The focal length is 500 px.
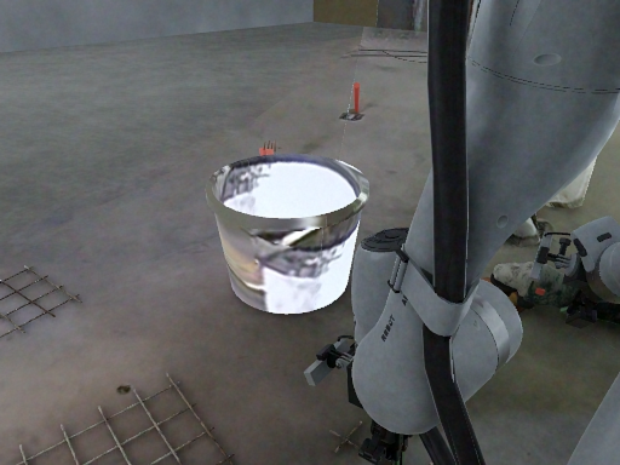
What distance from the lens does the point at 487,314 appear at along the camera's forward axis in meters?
0.450

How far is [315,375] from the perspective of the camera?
2.111ft

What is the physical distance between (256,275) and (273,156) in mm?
293

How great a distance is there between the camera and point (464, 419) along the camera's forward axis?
1.161 feet

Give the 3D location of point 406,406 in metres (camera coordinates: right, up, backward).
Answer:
(0.077, -0.139, -0.398)

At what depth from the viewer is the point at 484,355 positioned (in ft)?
1.416

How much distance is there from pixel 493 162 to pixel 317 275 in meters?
0.618

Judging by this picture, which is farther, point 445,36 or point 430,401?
point 430,401

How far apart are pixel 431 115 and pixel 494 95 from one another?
0.173 feet

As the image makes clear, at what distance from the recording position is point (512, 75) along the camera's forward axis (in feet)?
1.019

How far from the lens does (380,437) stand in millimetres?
595

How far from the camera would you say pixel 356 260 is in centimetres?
52.1

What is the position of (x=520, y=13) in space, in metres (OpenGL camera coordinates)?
(0.124, 0.130, -0.295)

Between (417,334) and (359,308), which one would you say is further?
(359,308)

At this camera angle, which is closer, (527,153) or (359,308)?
(527,153)

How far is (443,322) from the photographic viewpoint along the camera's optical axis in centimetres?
33.4

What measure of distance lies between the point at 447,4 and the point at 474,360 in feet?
0.928
